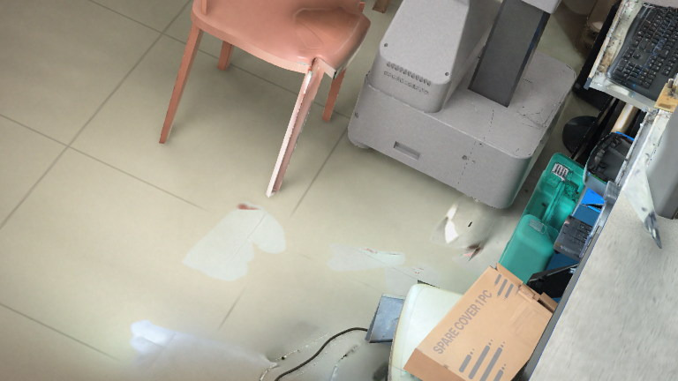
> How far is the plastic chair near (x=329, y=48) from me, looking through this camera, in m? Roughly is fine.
4.8m
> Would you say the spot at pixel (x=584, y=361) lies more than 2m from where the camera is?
yes
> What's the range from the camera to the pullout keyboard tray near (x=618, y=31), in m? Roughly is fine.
4.7m
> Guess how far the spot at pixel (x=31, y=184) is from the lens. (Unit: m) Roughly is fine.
4.8m
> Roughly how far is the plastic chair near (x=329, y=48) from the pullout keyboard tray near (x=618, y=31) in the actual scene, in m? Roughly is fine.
0.7m
